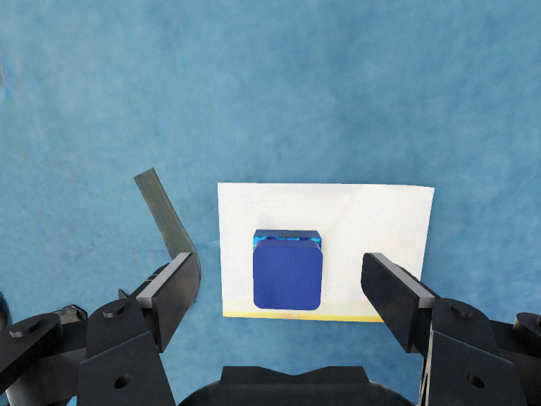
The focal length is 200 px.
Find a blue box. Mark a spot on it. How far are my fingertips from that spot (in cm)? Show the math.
Where the fingertips would meet: at (279, 264), depth ≈ 11.1 cm
Blue box: at (297, 265), depth ≈ 17.1 cm
Forward = object depth - fingertip depth = 17.1 - 11.1 = 6.0 cm
Right of the fingertips ≈ 1.8 cm
Down from the fingertips ≈ 2.0 cm
Distance = √(forward² + right² + down²) = √(6.0² + 1.8² + 2.0²) = 6.6 cm
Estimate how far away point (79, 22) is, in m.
0.18
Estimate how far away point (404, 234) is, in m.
0.20
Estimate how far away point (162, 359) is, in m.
0.25
